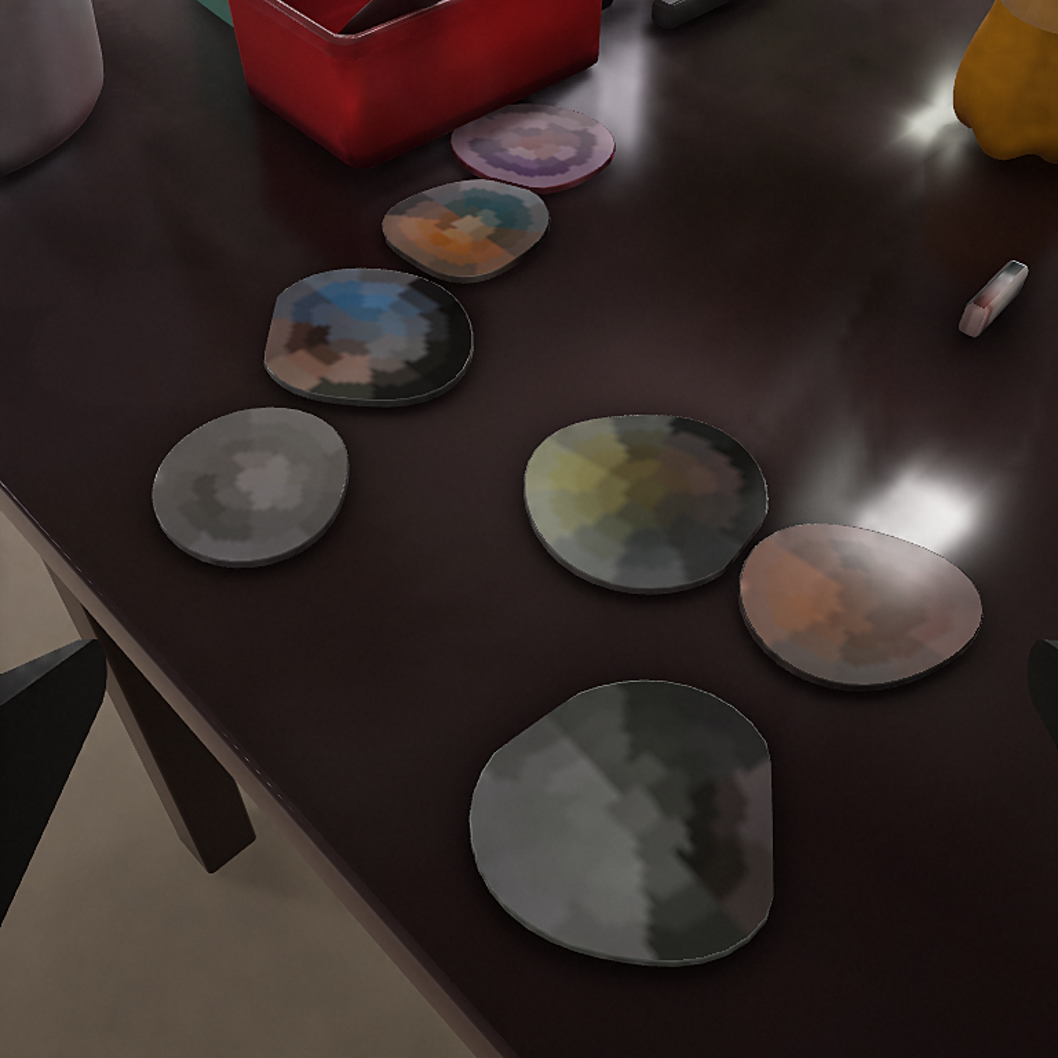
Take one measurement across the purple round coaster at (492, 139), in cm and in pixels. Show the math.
True size ≈ 6.8 cm
Edge pixels: (450, 149), (615, 149)
Size in pixels = 615 - 450 = 165 px
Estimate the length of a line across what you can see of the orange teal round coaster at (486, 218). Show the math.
True size ≈ 6.4 cm
Edge pixels: (390, 247), (549, 215)
Size in pixels = √((549 - 390)² + (247 - 215)²) = 162 px
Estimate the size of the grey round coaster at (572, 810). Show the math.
True size ≈ 7.7 cm
Edge pixels: (470, 823), (772, 823)
Size in pixels = 772 - 470 = 302 px
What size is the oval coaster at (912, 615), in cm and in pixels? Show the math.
True size ≈ 6.8 cm
Edge pixels: (738, 581), (973, 639)
Size in pixels = √((973 - 738)² + (639 - 581)²) = 242 px
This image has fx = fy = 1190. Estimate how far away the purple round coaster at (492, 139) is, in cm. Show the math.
Distance from the camera = focal length · true size / size in pixels = 1190 · 6.8 / 165 = 49.0 cm
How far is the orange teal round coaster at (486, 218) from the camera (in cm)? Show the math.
Distance from the camera = focal length · true size / size in pixels = 1190 · 6.4 / 162 = 47.0 cm
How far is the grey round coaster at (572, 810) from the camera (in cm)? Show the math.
Distance from the camera = focal length · true size / size in pixels = 1190 · 7.7 / 302 = 30.3 cm
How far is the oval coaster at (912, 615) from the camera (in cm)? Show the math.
Distance from the camera = focal length · true size / size in pixels = 1190 · 6.8 / 242 = 33.4 cm
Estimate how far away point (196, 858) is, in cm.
101.6
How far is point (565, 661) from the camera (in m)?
0.337
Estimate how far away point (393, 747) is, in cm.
31.9
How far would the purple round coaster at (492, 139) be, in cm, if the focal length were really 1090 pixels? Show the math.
Distance from the camera = focal length · true size / size in pixels = 1090 · 6.8 / 165 = 44.9 cm
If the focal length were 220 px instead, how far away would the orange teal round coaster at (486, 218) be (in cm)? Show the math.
Distance from the camera = focal length · true size / size in pixels = 220 · 6.4 / 162 = 8.7 cm
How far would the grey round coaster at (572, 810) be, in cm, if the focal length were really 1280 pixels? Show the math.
Distance from the camera = focal length · true size / size in pixels = 1280 · 7.7 / 302 = 32.6 cm
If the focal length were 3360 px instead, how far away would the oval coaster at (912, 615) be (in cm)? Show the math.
Distance from the camera = focal length · true size / size in pixels = 3360 · 6.8 / 242 = 94.4 cm
